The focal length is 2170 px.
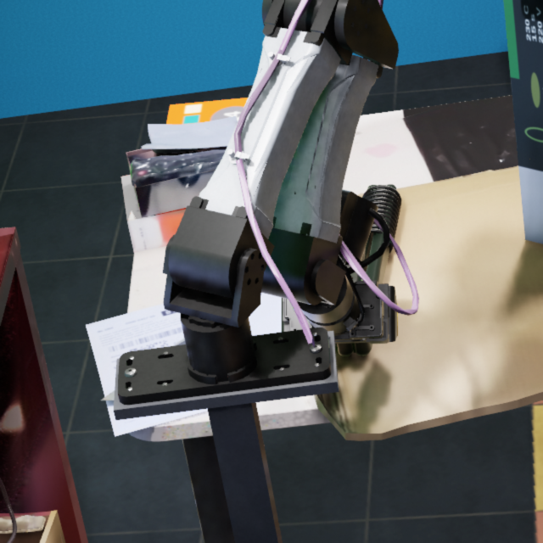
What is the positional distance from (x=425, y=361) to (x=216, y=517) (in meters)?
0.315

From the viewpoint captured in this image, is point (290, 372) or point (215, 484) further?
point (215, 484)

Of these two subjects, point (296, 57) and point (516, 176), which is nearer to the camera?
point (296, 57)

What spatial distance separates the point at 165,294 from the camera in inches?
78.90

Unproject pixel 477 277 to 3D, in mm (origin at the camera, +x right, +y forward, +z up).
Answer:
(231, 2434, -7)

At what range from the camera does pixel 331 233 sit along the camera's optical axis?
2099 millimetres

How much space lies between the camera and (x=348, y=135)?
6.912 ft

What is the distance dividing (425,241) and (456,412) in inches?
12.59

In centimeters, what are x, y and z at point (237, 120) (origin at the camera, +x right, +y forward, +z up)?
(-4.1, 260.7, 18.2)

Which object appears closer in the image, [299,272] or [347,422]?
[299,272]

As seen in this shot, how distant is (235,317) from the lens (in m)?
1.966

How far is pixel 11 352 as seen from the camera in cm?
282.5

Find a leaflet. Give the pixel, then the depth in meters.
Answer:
(176, 134), 2.580 meters

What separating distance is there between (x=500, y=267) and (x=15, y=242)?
65.3cm

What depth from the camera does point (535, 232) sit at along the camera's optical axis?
246.6 centimetres

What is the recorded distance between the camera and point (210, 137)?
257.9 cm

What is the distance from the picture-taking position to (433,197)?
2581 mm

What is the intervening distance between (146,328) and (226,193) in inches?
19.80
